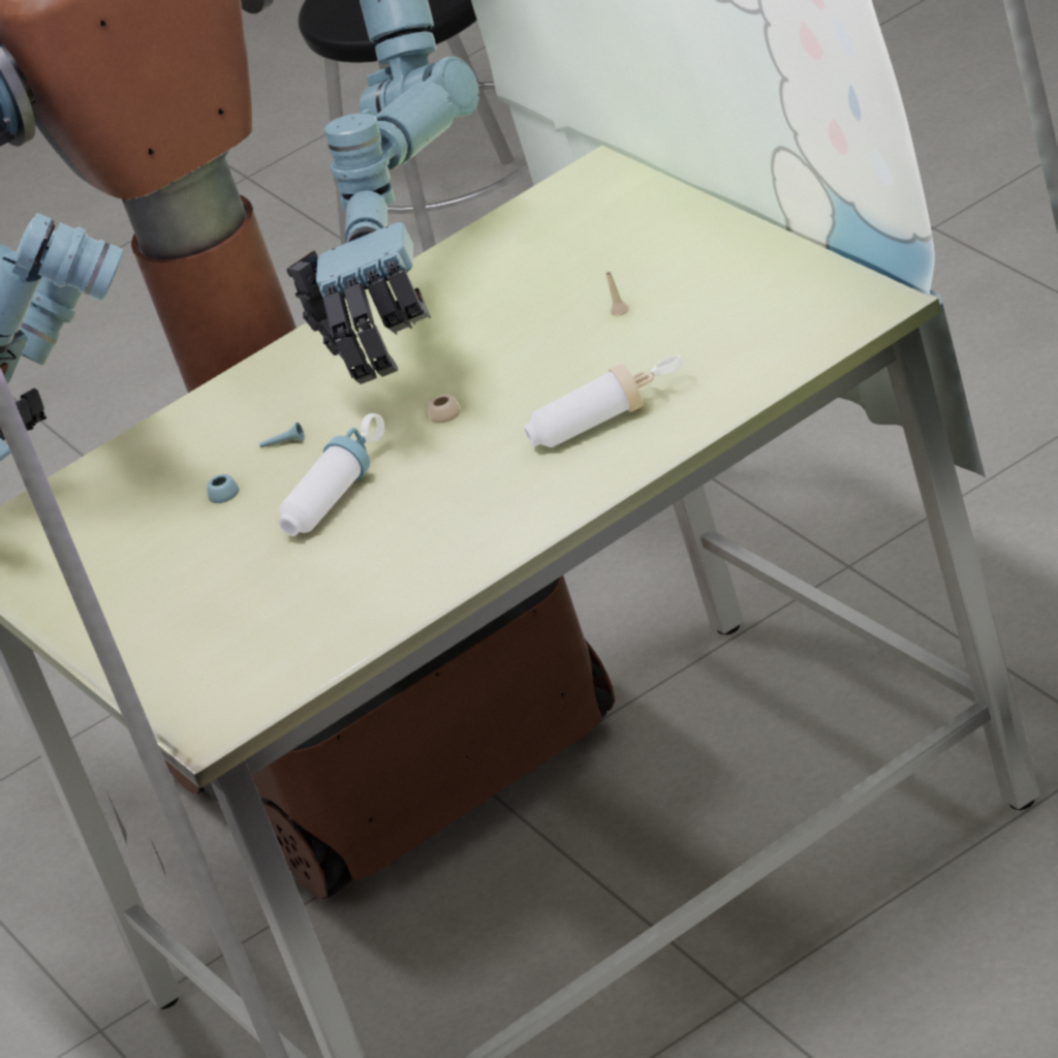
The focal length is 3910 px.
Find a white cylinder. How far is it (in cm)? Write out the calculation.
Location: (315, 493)
Edges: (318, 460), (347, 488)
Size in the image = √((347 − 318)² + (488 − 460)²) = 40 px
Real size ≈ 4.5 cm
Distance = focal length × real size ÷ size in the image = 3910 × 4.5 ÷ 40 = 439.9 cm
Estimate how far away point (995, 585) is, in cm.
521.3
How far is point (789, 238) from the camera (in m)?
4.62
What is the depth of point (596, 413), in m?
4.37
